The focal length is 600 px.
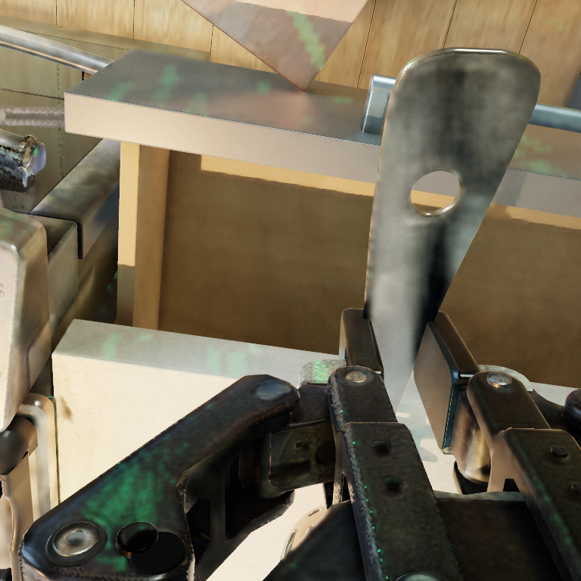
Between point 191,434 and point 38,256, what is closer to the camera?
point 191,434

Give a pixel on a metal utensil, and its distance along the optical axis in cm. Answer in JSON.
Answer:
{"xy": [467, 91], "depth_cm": 10.4}

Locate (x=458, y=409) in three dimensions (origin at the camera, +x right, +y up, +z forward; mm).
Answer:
(38, -27, 133)

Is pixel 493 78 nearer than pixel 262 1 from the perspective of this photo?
Yes

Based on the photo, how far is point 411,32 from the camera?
3.588 ft

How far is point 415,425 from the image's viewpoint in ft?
1.241

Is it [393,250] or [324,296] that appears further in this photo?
[324,296]

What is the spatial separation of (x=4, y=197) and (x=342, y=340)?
35.8cm

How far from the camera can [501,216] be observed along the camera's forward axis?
507 millimetres

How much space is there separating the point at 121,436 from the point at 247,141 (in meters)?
0.204

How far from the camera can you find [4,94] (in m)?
0.647

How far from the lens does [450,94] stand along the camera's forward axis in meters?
0.104

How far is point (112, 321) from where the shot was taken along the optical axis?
1.505 feet

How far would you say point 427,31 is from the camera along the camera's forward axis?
1092mm

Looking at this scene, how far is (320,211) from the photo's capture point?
506mm

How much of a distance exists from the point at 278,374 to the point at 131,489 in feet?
0.924

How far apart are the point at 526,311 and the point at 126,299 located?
360 mm

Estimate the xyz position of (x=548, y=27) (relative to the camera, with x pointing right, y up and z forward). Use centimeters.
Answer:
(46.9, 47.9, 108.7)
